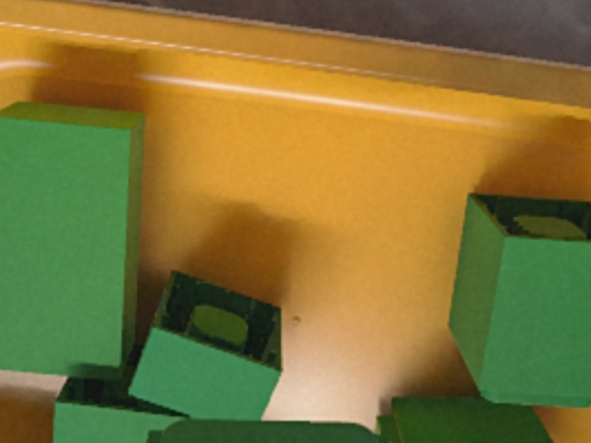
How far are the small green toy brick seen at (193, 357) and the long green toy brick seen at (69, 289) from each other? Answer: Approx. 1.3 inches.
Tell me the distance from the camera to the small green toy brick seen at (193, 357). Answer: Approx. 6.5 inches.
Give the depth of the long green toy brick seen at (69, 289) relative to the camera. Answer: Approx. 6.6 inches.
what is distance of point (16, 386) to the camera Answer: Approx. 8.0 inches.
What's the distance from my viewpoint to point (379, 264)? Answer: Approx. 7.6 inches.
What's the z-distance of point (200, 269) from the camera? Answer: Approx. 7.5 inches.
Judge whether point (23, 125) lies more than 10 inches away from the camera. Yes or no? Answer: No.
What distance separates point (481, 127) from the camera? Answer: Approx. 7.1 inches.
